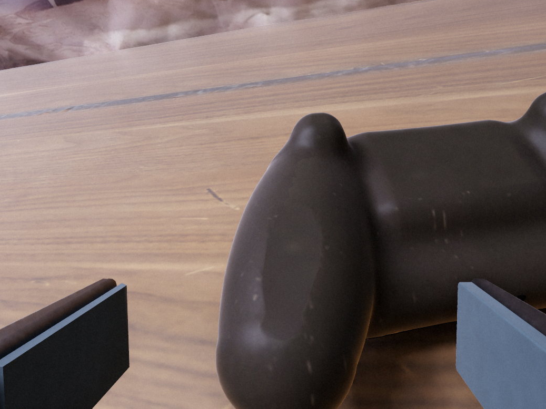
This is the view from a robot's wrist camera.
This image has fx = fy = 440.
gripper tip distance to the spot at (300, 208) = 3.0cm
jaw tip to the spot at (103, 124) distance = 38.4cm
